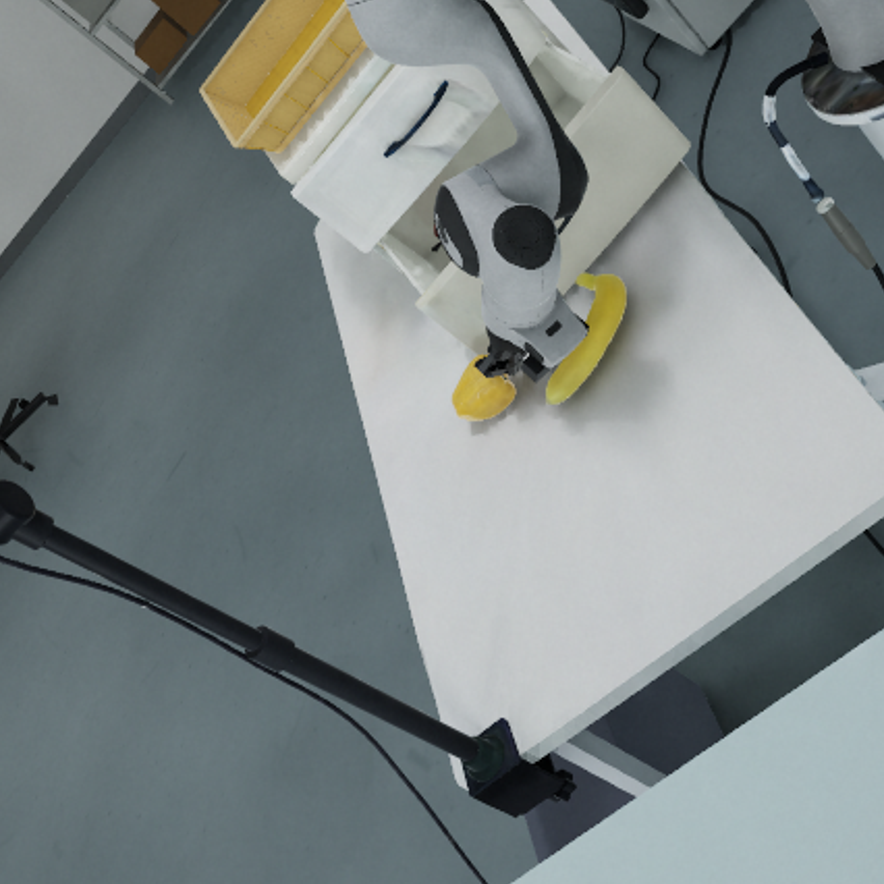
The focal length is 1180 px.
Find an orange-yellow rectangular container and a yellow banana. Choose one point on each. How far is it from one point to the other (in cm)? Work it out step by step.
Orange-yellow rectangular container: at (326, 40), depth ~ 159.7 cm
Yellow banana: at (604, 324), depth ~ 148.1 cm
Offset in the image plane ~ 54.0 cm
Depth offset = 159.7 - 148.1 = 11.6 cm
Total distance = sqrt(offset in the image plane**2 + depth offset**2) = sqrt(54.0**2 + 11.6**2) = 55.2 cm
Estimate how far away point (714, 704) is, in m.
2.06
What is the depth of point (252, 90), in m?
1.88
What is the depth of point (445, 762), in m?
2.49
